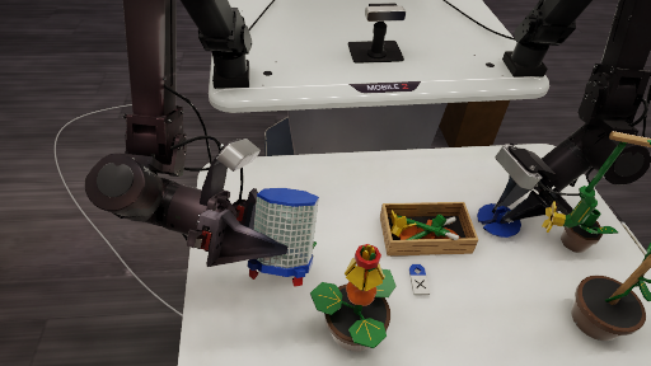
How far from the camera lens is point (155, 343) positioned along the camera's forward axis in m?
1.279

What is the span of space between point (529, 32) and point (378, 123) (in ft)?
1.246

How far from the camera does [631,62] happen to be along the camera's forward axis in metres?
0.611

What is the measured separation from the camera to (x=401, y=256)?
0.715 meters

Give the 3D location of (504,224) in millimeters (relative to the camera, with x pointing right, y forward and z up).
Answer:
(297, 757, -69)

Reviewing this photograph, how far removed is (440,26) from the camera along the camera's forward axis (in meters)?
1.083

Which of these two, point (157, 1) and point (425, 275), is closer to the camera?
point (157, 1)

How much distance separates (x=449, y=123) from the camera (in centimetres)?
191.0

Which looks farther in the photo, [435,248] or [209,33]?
[209,33]

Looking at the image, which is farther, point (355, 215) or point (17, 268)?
point (17, 268)

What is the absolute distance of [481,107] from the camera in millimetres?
1745

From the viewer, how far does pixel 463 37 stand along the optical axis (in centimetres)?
104.7

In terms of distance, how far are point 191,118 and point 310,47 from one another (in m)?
1.154

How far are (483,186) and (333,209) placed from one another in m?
0.283

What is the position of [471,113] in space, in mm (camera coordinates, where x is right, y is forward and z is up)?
(563, 1761, 268)

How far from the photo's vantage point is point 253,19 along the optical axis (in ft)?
3.516

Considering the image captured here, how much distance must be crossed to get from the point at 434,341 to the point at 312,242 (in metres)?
0.232

